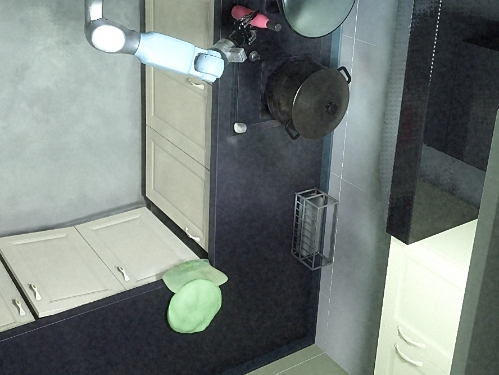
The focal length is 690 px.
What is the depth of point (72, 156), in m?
3.18
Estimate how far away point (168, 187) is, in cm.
312.2
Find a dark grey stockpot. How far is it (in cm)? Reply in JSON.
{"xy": [314, 115], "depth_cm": 249.5}
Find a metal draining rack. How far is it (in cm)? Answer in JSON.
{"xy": [311, 223], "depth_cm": 294.3}
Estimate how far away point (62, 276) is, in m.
2.77
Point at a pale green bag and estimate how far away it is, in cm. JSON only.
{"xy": [188, 297], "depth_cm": 269.8}
